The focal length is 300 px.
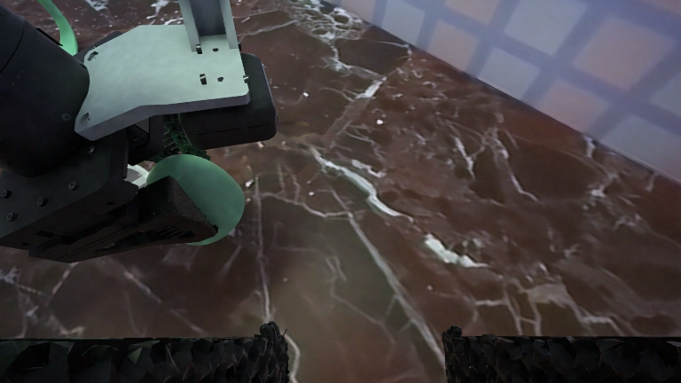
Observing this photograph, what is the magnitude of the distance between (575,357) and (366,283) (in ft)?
0.713

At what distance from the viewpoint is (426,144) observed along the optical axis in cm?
33.1

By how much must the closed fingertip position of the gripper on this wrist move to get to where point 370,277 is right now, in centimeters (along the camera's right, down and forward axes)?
(1.8, 2.5, 17.0)

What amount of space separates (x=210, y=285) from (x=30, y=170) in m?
0.143

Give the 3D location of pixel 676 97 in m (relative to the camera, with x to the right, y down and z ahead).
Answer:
(0.313, -0.087, 0.285)

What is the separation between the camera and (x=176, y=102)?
0.117 meters

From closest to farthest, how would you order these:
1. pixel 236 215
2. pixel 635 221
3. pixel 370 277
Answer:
pixel 236 215
pixel 370 277
pixel 635 221

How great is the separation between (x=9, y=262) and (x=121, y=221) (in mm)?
198

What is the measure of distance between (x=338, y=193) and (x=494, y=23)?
26.6cm

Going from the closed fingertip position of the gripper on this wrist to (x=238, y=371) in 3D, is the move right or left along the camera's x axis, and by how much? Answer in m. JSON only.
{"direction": "left", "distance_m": 0.023}

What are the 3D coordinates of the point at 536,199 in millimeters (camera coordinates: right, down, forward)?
(194, 8, 303)

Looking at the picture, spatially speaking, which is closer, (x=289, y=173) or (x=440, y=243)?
(x=440, y=243)

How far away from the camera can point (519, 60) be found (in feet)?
1.154

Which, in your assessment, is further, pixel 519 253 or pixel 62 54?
pixel 519 253

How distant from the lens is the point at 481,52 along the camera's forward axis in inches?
14.67

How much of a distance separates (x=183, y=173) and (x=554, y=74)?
38.4cm

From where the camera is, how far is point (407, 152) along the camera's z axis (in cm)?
32.3

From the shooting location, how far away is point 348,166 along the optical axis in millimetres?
309

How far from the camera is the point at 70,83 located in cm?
12.3

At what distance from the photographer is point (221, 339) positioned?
45 millimetres

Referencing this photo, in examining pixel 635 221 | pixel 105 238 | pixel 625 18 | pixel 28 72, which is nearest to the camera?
pixel 28 72

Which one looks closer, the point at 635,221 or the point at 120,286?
the point at 120,286

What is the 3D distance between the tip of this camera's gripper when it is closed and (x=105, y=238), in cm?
13.3

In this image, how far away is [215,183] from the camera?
20.5 cm

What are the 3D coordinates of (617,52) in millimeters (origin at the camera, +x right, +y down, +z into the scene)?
(266, -133, 292)

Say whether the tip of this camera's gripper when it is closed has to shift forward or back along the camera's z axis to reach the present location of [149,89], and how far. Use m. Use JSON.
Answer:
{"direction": "forward", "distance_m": 0.036}

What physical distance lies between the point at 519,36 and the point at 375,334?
345mm
